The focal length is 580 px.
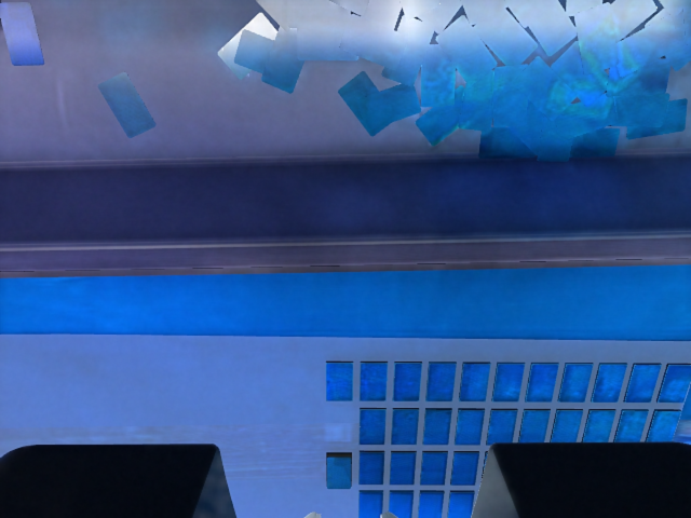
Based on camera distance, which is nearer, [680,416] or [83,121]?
[83,121]

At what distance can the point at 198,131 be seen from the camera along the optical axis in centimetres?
13.6

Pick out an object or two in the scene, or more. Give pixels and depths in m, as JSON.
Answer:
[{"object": "small blue rectangle", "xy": [336, 465], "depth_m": 0.173}]

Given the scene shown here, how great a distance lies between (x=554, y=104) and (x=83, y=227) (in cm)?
10.7

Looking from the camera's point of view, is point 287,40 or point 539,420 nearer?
point 287,40

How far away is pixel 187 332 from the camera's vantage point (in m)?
0.157

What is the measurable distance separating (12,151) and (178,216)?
0.155ft

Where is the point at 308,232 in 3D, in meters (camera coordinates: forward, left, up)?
(0.122, 0.008, 0.006)

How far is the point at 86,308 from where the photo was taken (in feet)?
0.502

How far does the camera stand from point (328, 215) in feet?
0.412

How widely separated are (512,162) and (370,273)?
0.144 ft

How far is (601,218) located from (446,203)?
33 mm

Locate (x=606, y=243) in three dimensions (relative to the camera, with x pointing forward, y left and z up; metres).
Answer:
(0.121, -0.054, 0.003)

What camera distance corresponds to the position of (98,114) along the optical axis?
13.4 centimetres

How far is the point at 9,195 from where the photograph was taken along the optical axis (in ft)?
0.434

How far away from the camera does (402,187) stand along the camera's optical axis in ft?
0.433

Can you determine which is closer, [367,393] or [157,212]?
[157,212]

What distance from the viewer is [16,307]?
0.153 m
